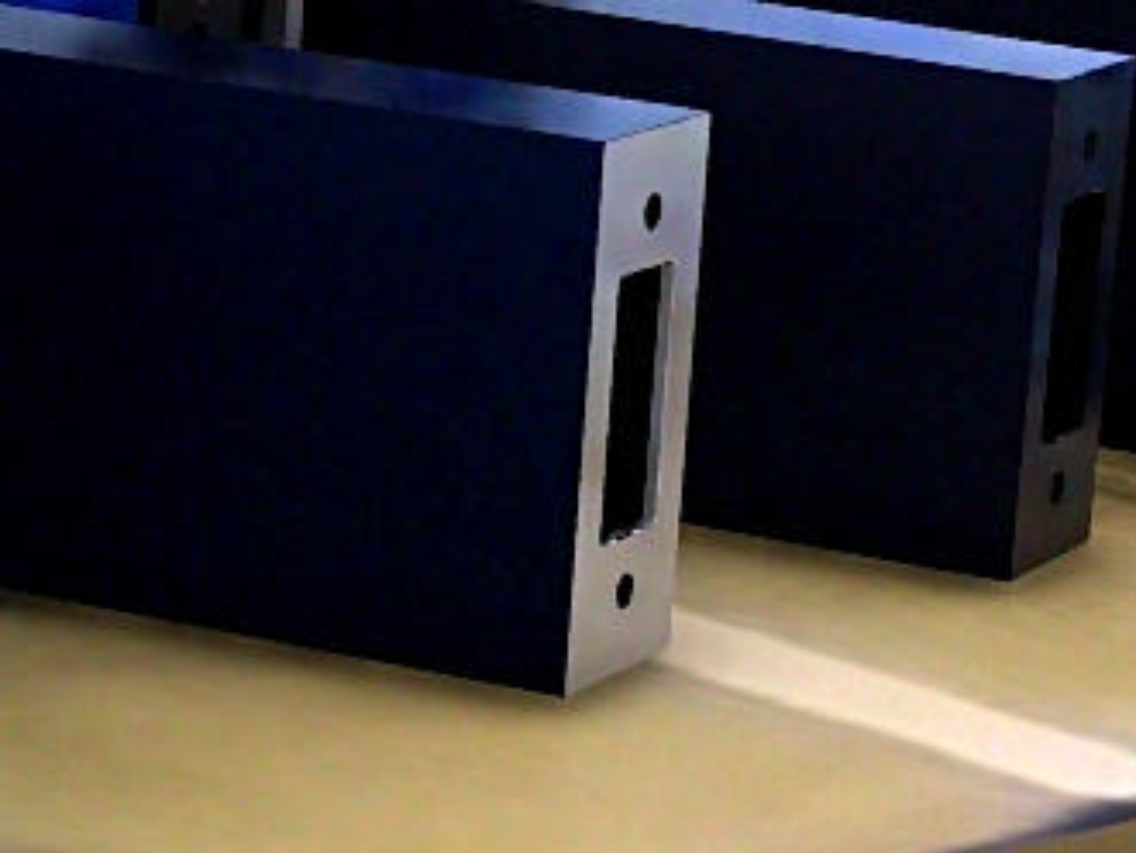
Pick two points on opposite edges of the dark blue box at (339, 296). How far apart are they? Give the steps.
Physical size ≈ 8.1 cm
Edges: (287, 643), (375, 62)
Size in pixels = √((375 - 287)² + (643 - 62)²) = 588 px
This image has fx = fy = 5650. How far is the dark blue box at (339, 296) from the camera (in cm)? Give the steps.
Depth = focal length · physical size / size in pixels = 5650 · 8.1 / 588 = 77.8 cm
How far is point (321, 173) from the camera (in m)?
0.761
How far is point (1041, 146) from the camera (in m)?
0.831
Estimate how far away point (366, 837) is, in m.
0.696
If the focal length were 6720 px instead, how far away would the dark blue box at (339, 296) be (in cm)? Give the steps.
Depth = focal length · physical size / size in pixels = 6720 · 8.1 / 588 = 92.6 cm
